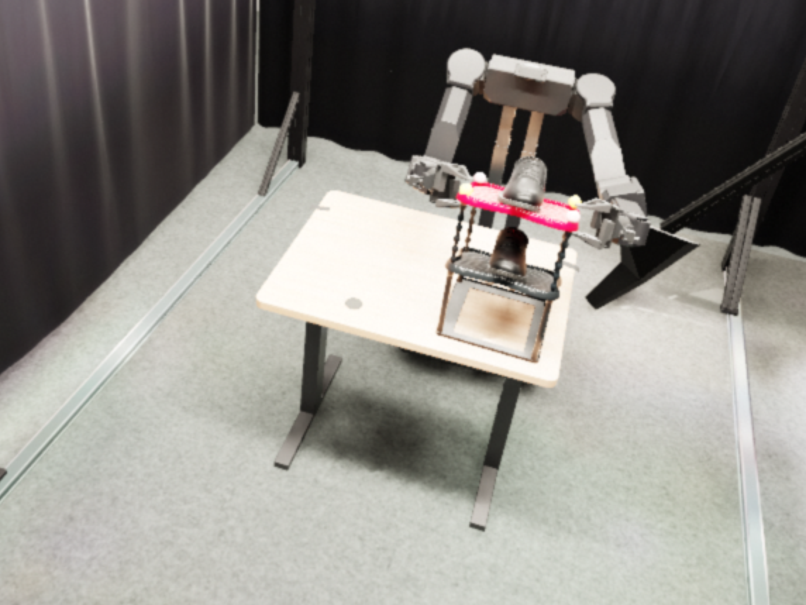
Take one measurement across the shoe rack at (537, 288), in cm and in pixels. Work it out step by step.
Real span ≈ 29.6 cm
Edge pixels: (452, 254), (562, 281)
Span in pixels = sqrt((562 - 452)^2 + (281 - 254)^2) = 113 px
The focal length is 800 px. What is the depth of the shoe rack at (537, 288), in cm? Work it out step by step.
Depth = focal length * real span / span in pixels = 800 * 29.6 / 113 = 209.6 cm
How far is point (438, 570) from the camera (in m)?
2.257
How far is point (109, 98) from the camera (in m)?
2.795
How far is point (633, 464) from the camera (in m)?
2.663
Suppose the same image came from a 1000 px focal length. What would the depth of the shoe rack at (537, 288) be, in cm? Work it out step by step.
Depth = focal length * real span / span in pixels = 1000 * 29.6 / 113 = 261.9 cm
